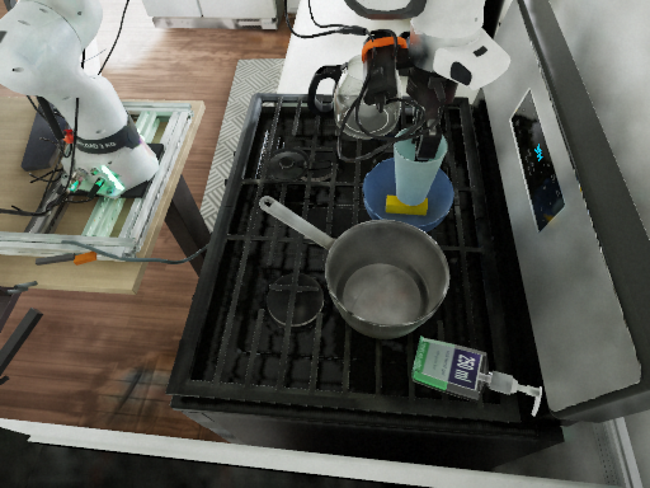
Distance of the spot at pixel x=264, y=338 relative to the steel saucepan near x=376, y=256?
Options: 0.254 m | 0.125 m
0.254 m
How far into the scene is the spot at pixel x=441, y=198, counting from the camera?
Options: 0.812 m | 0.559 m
0.812 m
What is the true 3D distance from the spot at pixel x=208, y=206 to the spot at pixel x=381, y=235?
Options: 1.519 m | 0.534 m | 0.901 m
1.519 m
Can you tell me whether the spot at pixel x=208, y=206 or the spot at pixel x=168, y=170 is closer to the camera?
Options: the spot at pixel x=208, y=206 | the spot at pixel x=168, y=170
the spot at pixel x=168, y=170
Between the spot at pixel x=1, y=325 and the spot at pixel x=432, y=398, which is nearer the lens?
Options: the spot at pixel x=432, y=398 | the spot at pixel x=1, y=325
the spot at pixel x=432, y=398
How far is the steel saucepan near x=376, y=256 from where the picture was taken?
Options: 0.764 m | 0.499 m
0.764 m
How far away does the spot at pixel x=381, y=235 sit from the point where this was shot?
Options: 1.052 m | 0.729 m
0.729 m
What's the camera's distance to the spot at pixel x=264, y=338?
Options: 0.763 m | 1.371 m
0.763 m
